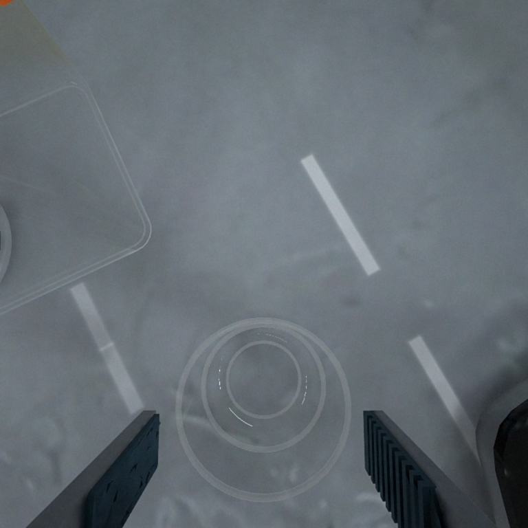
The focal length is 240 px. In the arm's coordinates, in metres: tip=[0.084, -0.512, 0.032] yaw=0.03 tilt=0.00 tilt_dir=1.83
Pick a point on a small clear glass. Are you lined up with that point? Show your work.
Small clear glass: at (295, 429)
Going straight down, the gripper lands at: (263, 394)
Offset right in the picture ≈ 0.019 m
Offset up in the picture ≈ -0.017 m
Picture right, in the arm's axes = (cos(yaw), sin(yaw)) = (cos(0.03), sin(0.03)) = (1.000, 0.030)
Picture up, in the arm's axes = (-sin(yaw), cos(yaw)) = (-0.030, 1.000)
Move = offset right · picture right + offset up · picture up = 0.019 · (1.000, 0.030) + (-0.017) · (-0.030, 1.000) = (0.020, -0.016) m
Goal = tip + move = (0.084, -0.512) + (0.020, -0.016) = (0.104, -0.528) m
Length of the move = √(0.020² + (-0.016)²) = 0.026 m
Lined up (within 0.02 m)? 0.026 ≥ 0.02, so no
